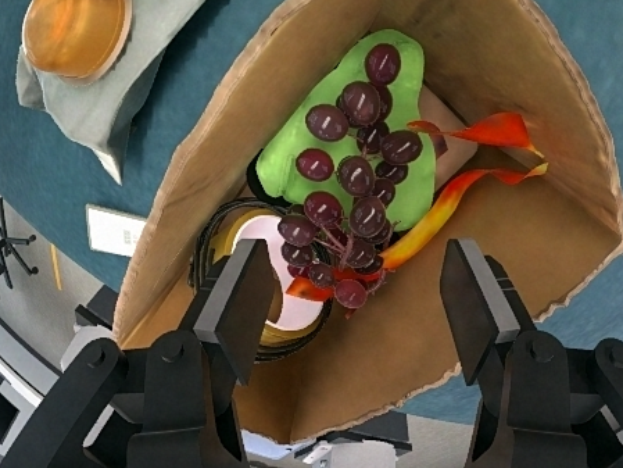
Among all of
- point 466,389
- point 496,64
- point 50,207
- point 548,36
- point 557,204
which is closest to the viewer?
point 548,36

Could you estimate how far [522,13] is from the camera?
0.05m

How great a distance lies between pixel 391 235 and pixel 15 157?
49.4cm

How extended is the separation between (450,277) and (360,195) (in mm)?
81

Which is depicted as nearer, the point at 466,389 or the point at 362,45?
the point at 362,45

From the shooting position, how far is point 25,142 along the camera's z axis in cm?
27.2

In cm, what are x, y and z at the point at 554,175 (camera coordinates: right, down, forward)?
(11.0, -2.5, 10.8)

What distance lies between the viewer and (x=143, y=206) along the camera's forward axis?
287 millimetres

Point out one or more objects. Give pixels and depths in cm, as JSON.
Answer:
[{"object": "dark red grapes", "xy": [304, 222], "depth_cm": 17.6}, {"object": "coiled black cable", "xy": [222, 211], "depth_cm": 20.2}, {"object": "orange jelly cup", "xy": [96, 18], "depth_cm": 12.7}]

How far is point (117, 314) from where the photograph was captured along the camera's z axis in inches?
5.26

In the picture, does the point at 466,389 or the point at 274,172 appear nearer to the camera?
the point at 274,172

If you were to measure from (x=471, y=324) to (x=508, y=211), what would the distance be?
0.10m

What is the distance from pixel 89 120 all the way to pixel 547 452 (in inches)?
10.84

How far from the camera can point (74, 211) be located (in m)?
0.31

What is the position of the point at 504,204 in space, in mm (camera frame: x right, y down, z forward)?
(104, -15, 143)

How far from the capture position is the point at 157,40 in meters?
0.17

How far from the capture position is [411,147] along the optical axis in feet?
0.48

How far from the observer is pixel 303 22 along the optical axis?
69 mm
